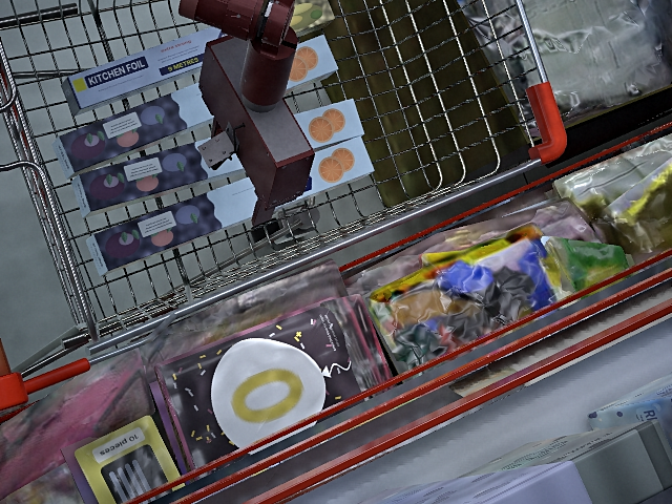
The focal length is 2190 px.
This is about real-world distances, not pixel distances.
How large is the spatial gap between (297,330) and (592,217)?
34.5cm

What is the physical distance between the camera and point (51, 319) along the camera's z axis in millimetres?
2755

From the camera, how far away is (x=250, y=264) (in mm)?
2432

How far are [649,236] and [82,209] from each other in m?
0.617

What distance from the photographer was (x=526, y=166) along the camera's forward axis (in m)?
2.295

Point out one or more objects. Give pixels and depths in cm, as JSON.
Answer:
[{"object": "shopping cart", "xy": [291, 218], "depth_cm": 278.1}, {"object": "cling film box", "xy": [179, 228], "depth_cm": 237.4}]

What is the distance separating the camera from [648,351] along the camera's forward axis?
112.5 centimetres

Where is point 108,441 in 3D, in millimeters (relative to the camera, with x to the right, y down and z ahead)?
(-205, 171, 1977)

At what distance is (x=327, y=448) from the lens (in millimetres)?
1433

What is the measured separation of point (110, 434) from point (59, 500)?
75 mm

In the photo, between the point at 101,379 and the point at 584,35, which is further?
the point at 584,35

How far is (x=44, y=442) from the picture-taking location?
197.3 cm

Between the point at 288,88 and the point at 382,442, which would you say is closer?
the point at 382,442

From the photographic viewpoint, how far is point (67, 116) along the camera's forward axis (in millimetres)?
2802

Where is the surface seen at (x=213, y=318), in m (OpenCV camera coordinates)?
(-0.113, 0.062, 2.030)

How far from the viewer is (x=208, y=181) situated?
7.932 feet

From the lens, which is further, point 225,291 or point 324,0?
point 324,0

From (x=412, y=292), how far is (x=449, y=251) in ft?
0.201
